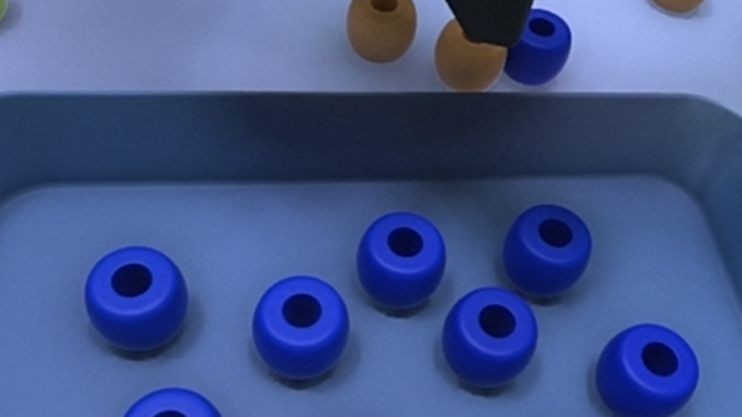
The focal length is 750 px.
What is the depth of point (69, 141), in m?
0.23
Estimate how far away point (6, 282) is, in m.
0.23
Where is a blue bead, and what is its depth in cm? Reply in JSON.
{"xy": [294, 316], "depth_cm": 22.4}
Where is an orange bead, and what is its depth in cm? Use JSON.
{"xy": [388, 25], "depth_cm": 28.5}
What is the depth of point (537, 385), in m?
0.23
